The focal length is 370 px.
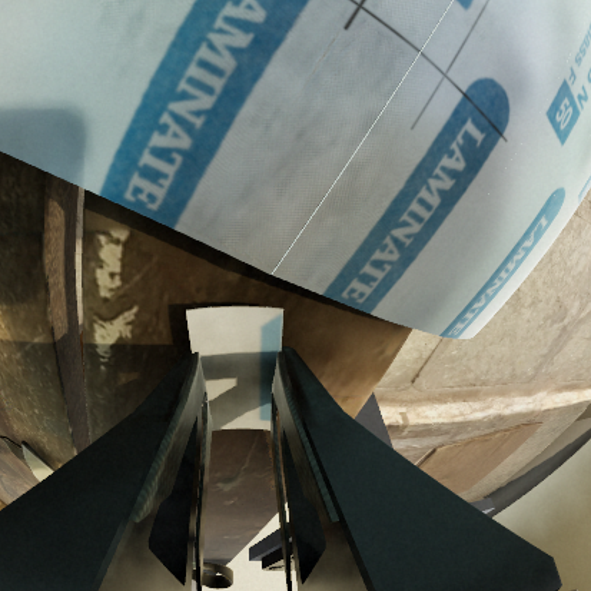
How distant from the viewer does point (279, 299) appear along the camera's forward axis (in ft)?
0.294

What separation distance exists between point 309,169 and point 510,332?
1.158 metres

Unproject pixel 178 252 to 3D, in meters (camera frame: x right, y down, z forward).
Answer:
(-0.026, -0.009, 0.079)

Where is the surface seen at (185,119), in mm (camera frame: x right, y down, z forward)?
(-18, -28, 52)

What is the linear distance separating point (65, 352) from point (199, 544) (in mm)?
73

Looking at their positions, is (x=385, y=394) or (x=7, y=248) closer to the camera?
(x=7, y=248)

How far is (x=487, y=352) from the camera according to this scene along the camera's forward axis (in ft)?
3.367

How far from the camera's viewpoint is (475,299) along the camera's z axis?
103 millimetres

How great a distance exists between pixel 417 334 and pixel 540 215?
2.768ft

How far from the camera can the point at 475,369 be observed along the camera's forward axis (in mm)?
1065

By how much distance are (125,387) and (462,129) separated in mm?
115

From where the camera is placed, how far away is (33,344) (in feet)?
0.292

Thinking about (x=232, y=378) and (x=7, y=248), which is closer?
(x=7, y=248)

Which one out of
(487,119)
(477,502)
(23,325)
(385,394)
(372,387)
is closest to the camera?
(487,119)

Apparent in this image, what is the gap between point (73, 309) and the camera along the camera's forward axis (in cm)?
10.5

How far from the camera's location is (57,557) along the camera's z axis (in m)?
0.027

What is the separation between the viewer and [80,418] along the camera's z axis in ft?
0.434
